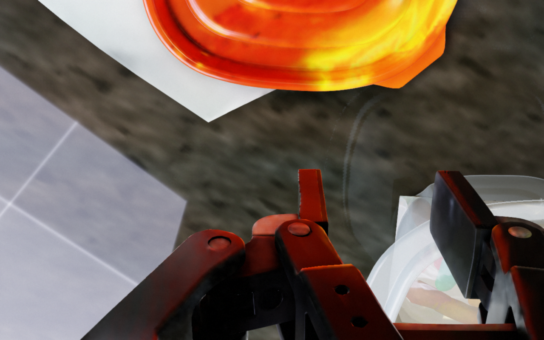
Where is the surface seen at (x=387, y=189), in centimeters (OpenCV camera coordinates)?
(6.8, 1.2, 31.4)

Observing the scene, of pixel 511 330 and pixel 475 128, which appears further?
pixel 475 128

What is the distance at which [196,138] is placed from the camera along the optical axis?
0.30 m

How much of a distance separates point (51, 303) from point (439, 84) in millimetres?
283

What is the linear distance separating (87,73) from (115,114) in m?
0.03

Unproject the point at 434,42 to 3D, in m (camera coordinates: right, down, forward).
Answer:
(0.079, -0.062, 0.259)

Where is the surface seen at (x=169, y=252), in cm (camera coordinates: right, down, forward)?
(-6.5, 5.2, 33.8)

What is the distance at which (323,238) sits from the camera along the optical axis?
122mm

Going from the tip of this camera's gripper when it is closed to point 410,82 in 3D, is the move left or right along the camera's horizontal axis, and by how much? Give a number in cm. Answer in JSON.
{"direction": "right", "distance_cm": 4.0}

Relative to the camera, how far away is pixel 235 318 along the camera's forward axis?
12.1cm

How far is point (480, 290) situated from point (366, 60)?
16.5 cm

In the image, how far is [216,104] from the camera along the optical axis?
0.29 m

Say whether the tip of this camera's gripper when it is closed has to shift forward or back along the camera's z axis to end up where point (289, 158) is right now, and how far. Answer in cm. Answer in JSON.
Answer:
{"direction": "forward", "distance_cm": 13.4}

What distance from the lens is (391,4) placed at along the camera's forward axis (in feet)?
0.84

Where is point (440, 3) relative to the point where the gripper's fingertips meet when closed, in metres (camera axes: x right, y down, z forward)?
(0.047, -0.088, 0.082)

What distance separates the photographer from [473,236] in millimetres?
134

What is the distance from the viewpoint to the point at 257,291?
12.0 cm

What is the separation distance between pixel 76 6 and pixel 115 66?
1.36 inches

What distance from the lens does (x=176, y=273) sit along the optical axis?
0.11 metres

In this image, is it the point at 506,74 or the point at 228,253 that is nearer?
the point at 228,253

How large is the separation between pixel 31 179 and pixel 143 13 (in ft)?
0.41

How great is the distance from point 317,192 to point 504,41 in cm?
17.6

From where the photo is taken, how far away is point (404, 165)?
0.31 meters

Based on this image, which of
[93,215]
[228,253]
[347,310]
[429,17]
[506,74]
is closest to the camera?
[347,310]

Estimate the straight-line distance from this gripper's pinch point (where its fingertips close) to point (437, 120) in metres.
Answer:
0.14

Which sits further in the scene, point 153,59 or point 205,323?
point 153,59

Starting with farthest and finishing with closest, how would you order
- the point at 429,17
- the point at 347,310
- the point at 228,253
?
the point at 429,17 > the point at 228,253 > the point at 347,310
